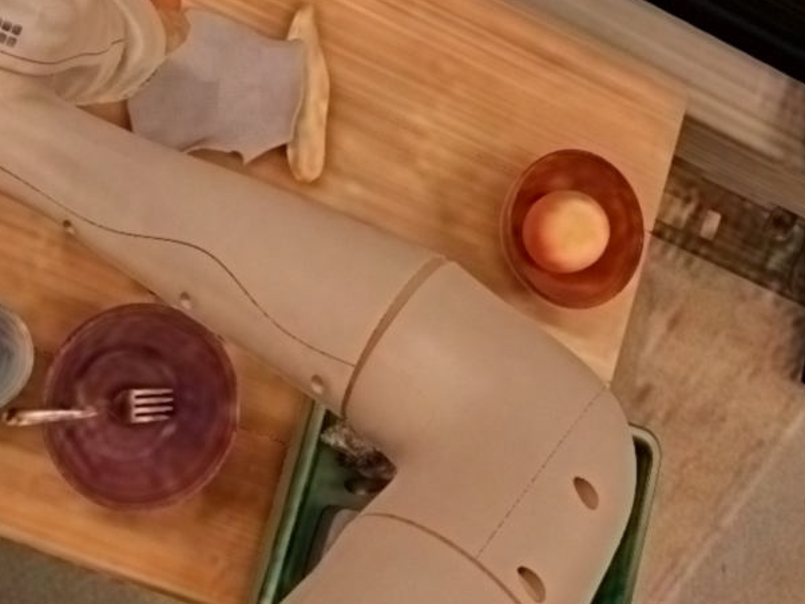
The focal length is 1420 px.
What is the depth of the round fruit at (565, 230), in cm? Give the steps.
True span ~ 7.7 cm
Edges: (535, 261), (595, 201)
Span in pixels = sqrt((595 - 535)**2 + (261 - 201)**2) = 85 px
Distance from the camera = focal length * true span / span in pixels = 1420 * 7.7 / 85 = 128.6 cm
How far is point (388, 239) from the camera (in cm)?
67.6
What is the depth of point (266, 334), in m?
0.670
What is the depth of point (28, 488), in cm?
112.8
